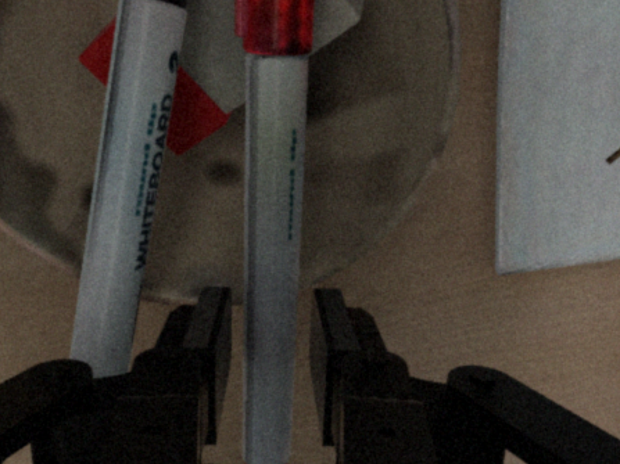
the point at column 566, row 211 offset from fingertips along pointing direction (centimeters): 6.5
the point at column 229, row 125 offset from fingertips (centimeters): 1.3 to the left; 4.5 up; 5.5 forward
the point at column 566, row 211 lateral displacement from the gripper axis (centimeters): 10.0 to the right
